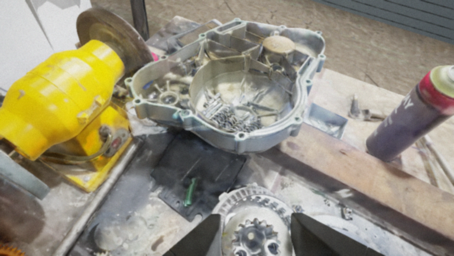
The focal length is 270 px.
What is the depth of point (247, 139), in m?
0.28
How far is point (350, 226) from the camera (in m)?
0.34
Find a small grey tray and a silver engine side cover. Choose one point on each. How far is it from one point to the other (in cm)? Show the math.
Small grey tray: pixel (322, 115), depth ≈ 43.1 cm
Silver engine side cover: pixel (220, 56), depth ≈ 40.3 cm
Offset in the image plane ≈ 18.7 cm
Depth offset = 43.1 − 40.3 = 2.8 cm
Total distance = √(offset in the image plane² + depth offset²) = √(18.7² + 2.8²) = 18.9 cm
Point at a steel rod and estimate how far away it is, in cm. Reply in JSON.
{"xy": [80, 223], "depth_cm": 32.4}
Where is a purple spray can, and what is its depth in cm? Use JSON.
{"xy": [404, 127], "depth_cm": 34.3}
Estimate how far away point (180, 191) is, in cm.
36.0
